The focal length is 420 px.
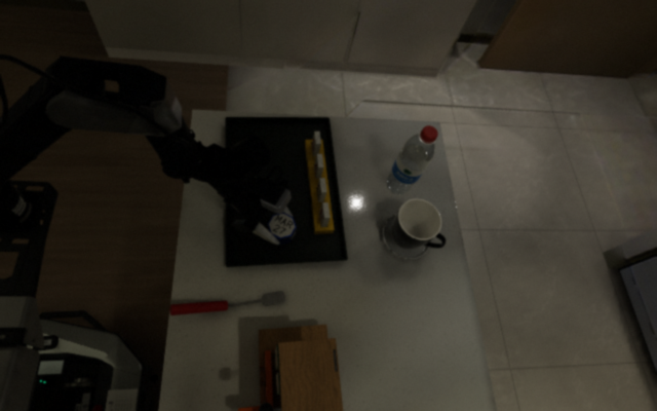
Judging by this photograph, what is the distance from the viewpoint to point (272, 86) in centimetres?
210.4

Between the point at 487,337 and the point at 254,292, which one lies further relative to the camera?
the point at 487,337

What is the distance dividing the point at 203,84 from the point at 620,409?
230.1 cm

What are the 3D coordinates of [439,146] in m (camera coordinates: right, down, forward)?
(0.275, -0.146, 1.028)

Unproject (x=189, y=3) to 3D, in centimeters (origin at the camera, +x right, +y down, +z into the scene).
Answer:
(-59.7, -86.6, 178.6)

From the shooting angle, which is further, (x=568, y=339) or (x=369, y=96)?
(x=369, y=96)

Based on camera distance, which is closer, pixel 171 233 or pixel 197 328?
pixel 197 328

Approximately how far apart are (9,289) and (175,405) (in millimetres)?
348

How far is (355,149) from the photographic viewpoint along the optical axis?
0.987 metres

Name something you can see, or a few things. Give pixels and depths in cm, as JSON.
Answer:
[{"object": "clear water bottle", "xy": [397, 178], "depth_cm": 88.7}, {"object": "cup", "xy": [416, 229], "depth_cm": 90.4}]

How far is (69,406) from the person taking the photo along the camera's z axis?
118.9 cm

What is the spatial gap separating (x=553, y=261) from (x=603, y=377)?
50.1 centimetres

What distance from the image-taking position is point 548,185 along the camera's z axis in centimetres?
209.3

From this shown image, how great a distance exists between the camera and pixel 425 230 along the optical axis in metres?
0.882

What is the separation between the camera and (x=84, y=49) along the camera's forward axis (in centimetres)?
203.2

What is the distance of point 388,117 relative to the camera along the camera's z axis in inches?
83.83

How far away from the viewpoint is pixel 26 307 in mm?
705

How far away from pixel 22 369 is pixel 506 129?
221.1 cm
